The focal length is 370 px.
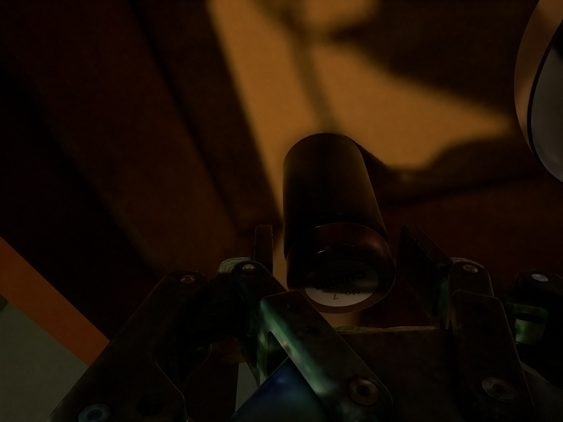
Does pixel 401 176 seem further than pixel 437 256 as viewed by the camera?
Yes

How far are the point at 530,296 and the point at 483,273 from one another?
0.014 meters

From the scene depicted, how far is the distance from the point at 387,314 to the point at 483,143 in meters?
0.115

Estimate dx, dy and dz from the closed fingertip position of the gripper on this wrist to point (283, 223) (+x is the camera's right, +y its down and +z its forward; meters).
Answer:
(-0.022, -0.007, 0.011)

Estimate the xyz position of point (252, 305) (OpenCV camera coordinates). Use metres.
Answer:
(-0.008, 0.026, 0.101)

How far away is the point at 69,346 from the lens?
0.121 m

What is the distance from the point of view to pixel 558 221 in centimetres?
20.1

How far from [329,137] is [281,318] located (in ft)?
0.447

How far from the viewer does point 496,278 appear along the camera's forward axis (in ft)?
0.414

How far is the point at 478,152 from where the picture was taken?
0.722 ft

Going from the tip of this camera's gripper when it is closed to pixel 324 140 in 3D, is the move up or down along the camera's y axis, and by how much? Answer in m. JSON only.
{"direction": "up", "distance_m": 0.051}

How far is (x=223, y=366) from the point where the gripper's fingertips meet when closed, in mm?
96

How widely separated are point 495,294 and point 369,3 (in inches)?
5.26

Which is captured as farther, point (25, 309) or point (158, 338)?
point (25, 309)

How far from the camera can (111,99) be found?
13.7cm

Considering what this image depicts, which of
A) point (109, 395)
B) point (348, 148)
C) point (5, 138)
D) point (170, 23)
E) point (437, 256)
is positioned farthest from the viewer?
point (348, 148)

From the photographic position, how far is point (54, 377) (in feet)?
1.052

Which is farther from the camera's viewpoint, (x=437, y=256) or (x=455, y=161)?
(x=455, y=161)

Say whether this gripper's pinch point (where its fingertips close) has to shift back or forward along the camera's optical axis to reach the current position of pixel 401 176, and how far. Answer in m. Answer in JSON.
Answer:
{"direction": "forward", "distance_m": 0.061}

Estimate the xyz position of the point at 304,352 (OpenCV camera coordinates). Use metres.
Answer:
(0.005, 0.029, 0.077)

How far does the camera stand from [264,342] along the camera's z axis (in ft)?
0.315

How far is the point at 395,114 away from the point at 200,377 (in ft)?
0.548

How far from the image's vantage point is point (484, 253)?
198mm

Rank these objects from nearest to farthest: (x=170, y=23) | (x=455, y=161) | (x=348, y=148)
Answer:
(x=170, y=23), (x=348, y=148), (x=455, y=161)

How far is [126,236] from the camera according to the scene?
0.138m

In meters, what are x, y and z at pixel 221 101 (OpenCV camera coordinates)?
(-0.032, -0.058, 0.199)

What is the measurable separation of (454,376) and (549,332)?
0.208 ft
